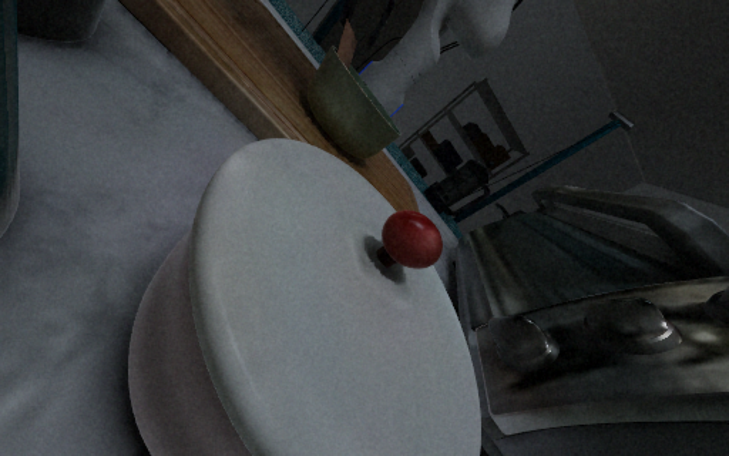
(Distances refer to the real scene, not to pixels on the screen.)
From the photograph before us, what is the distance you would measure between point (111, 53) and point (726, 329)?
33.8 centimetres

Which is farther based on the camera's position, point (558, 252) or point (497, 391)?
point (558, 252)

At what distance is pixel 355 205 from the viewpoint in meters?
0.086

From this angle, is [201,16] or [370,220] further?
[201,16]

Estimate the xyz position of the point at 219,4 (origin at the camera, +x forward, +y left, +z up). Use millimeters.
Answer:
(205, 135, 208)

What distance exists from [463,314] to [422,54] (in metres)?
0.635

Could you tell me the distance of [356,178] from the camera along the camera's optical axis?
0.105 meters

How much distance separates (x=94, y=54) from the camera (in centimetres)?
10.4

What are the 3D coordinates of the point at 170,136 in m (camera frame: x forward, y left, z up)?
(0.111, 0.098, 0.047)

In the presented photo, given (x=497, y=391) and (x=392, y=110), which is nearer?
(x=497, y=391)

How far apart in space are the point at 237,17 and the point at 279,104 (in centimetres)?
12.8

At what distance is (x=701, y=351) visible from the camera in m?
0.105

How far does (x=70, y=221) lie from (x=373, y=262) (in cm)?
9.5

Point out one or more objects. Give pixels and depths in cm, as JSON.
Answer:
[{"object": "white lid", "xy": [338, 289], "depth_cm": 5.1}, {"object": "green bowl", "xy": [346, 111], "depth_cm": 20.5}, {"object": "brown tea bag", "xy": [343, 56], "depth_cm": 21.5}]

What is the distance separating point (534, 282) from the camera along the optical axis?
211 millimetres

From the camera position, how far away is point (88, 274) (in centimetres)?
6.5

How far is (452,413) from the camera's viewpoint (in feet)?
0.194

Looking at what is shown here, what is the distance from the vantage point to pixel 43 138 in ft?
0.242
